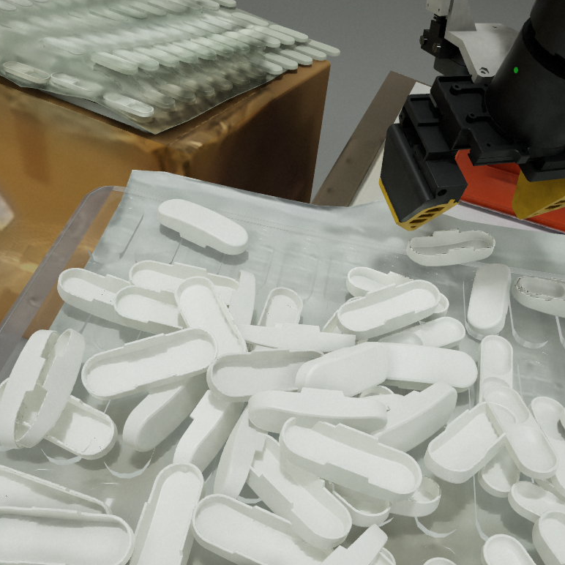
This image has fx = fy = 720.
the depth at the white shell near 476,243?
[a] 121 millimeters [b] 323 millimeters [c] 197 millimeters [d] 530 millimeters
[d]

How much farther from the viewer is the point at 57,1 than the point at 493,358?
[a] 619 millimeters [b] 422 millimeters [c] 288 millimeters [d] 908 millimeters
[a]

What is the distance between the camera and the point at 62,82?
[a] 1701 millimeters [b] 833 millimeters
[b]

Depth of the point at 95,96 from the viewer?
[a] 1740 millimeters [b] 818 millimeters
[b]

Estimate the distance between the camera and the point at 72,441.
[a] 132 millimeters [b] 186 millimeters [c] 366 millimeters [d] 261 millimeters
[c]

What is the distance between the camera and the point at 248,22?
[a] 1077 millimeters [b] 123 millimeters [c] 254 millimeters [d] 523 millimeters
[a]

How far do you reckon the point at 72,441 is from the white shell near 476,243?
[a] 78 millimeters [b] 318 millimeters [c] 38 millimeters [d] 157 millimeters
[b]

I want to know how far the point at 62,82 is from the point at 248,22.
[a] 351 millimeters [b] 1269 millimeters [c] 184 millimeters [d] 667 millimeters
[a]

